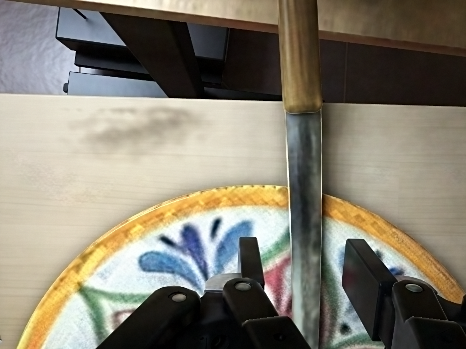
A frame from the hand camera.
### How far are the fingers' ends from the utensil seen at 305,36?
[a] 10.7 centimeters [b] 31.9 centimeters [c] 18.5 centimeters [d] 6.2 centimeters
a

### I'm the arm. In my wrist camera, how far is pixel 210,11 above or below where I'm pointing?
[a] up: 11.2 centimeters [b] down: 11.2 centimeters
a

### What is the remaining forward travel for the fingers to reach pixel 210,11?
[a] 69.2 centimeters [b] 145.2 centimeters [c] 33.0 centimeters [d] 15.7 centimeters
d

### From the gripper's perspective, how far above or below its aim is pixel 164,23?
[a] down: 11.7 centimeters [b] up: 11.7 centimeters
b

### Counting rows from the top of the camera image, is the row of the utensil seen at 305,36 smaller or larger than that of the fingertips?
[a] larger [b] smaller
b

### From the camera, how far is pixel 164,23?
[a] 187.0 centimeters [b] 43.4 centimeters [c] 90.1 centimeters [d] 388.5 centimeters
b

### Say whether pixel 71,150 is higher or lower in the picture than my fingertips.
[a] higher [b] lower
a

